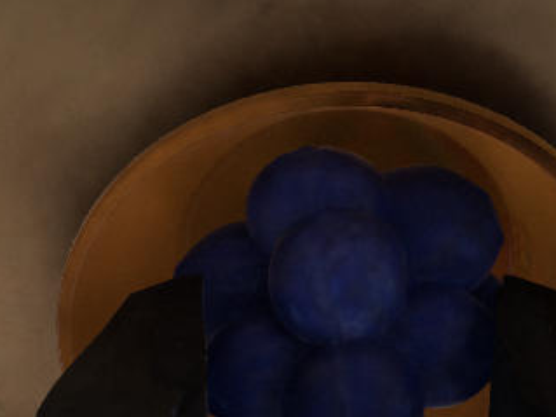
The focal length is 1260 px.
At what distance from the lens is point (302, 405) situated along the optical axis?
150mm

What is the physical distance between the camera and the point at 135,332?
0.487ft

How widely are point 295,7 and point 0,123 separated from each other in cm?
4.6

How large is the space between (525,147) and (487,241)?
0.048 ft

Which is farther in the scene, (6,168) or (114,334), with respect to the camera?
(6,168)

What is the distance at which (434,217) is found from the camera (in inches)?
6.26

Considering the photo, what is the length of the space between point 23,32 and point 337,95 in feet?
0.170

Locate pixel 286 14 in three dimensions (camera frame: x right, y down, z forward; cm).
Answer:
(0.1, -2.7, 17.4)

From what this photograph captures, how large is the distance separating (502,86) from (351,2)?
2.5cm

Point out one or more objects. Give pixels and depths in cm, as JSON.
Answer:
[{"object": "blueberries", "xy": [370, 342], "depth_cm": 15.3}]

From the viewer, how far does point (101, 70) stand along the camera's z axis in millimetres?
179

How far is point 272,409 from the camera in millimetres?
158

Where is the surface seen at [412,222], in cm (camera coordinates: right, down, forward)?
(1.7, 0.2, 15.9)

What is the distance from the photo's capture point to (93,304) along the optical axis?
172 millimetres

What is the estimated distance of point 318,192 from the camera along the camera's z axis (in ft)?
0.513

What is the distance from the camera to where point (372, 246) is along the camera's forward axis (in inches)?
5.99
